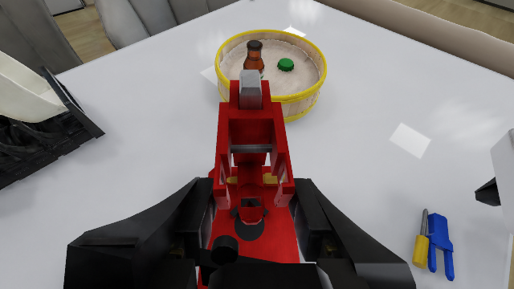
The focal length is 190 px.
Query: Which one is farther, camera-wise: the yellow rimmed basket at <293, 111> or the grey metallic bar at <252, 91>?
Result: The yellow rimmed basket
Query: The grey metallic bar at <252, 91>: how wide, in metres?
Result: 0.013 meters
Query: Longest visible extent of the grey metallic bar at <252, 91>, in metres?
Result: 0.025 meters
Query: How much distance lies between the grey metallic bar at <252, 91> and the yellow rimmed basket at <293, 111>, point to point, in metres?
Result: 0.230 meters
